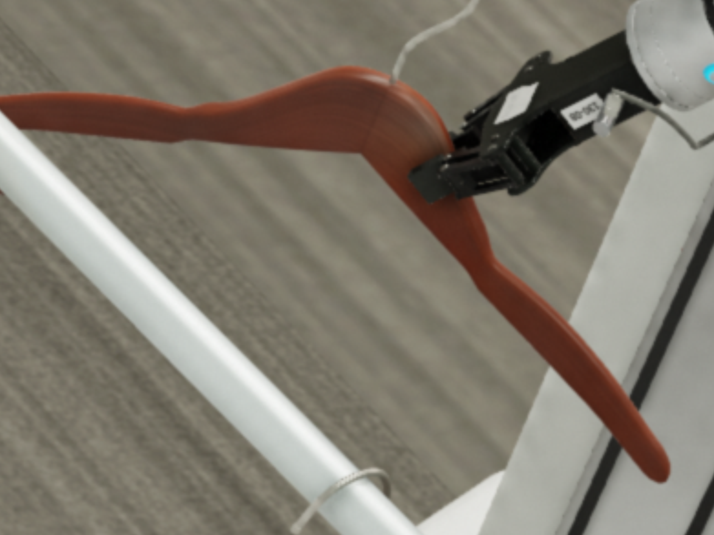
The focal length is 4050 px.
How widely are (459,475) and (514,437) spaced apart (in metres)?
0.08

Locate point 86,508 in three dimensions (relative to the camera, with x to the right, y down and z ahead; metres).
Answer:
(-0.233, 0.208, 3.493)

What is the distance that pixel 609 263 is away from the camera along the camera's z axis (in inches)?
103.53

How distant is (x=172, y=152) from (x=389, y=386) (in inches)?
13.43

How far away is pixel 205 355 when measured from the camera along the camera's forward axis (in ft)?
5.98

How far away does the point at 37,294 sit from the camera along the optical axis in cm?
367.6

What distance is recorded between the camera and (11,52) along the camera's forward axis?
392.1 cm

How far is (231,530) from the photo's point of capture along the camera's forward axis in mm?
3522

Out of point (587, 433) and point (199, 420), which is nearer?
point (587, 433)

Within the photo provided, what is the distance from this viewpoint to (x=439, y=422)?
12.138ft

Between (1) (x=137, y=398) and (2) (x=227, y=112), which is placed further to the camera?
(1) (x=137, y=398)

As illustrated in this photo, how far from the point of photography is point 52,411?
357.0 centimetres

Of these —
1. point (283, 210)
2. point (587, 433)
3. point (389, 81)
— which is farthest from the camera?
point (283, 210)

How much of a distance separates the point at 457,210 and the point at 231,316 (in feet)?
5.81

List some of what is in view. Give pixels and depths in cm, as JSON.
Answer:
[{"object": "brown wooden hanger", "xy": [389, 110], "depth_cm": 194.2}, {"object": "metal clothes rack", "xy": [128, 291], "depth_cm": 184.5}]

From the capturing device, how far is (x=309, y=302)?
12.377 feet

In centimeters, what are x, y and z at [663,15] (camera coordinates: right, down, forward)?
(14.1, -11.5, 185.3)

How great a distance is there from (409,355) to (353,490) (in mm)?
1979
